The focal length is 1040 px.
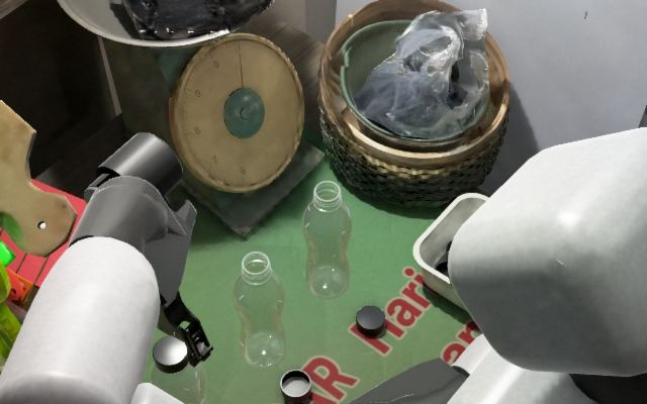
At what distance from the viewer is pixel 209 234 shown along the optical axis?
4.977 feet

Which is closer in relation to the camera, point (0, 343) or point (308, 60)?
point (0, 343)

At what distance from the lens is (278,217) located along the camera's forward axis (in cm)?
153.6

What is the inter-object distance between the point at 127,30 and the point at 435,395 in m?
0.607

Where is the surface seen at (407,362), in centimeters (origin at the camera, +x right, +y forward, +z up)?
(11.2, 138.6, -21.3)

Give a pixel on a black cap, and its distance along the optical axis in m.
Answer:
[374, 315], 1.410 m

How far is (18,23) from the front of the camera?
5.346ft

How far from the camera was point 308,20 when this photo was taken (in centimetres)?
180.2

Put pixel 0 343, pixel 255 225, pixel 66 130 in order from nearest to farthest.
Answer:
pixel 0 343 → pixel 255 225 → pixel 66 130

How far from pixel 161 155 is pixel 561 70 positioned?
791 mm

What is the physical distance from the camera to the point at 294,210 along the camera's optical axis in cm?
154.4

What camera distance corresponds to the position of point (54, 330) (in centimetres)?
65.0

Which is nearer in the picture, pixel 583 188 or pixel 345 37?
pixel 583 188

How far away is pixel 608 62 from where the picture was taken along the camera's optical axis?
1.456 metres

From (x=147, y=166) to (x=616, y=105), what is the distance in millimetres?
826

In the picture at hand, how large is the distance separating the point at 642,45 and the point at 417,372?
0.574m

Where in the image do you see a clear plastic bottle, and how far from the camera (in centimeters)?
(327, 229), 131.9 centimeters

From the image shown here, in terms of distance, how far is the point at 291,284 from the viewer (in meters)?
1.463

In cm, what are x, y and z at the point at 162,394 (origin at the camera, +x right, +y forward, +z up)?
(-10.1, 65.4, -12.1)
